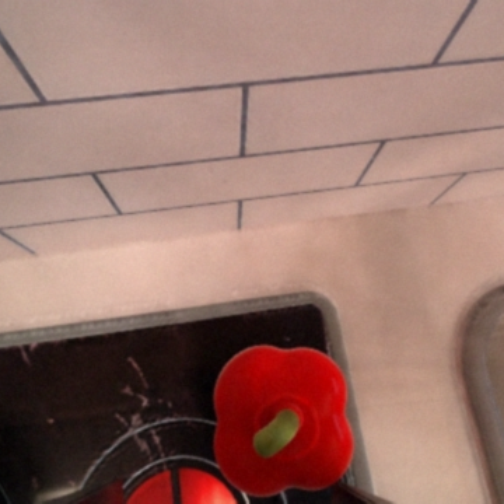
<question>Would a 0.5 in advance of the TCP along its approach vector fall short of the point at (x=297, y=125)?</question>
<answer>yes</answer>
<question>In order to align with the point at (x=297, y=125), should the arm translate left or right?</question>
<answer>right</answer>
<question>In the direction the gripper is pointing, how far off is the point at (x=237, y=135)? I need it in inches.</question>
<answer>1.2 in</answer>
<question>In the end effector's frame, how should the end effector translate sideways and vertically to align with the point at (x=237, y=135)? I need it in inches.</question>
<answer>right 0.2 in / up 4.5 in</answer>
